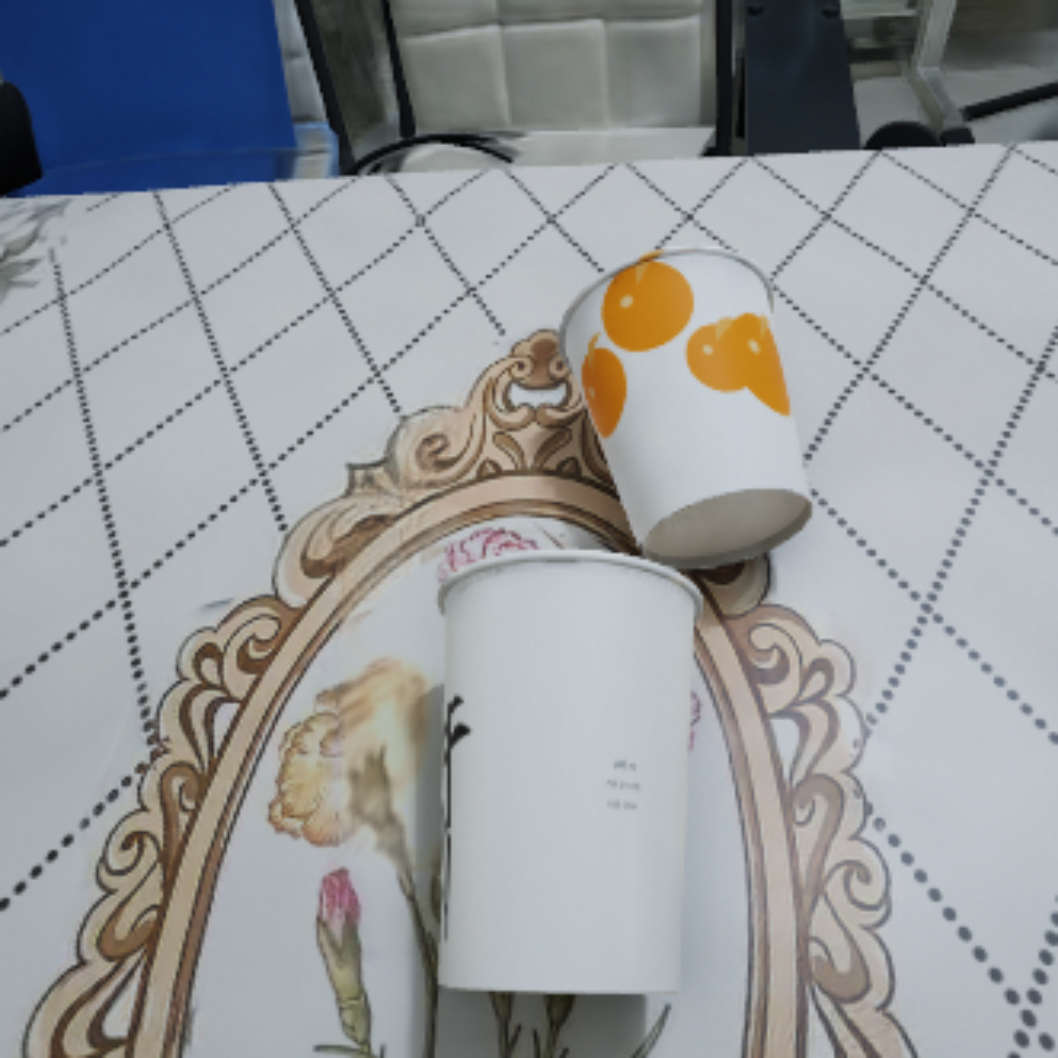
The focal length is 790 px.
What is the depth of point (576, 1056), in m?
0.188
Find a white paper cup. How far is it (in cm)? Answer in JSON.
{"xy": [560, 647], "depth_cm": 18.3}
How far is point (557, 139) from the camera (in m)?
0.997
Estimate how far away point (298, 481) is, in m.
0.307
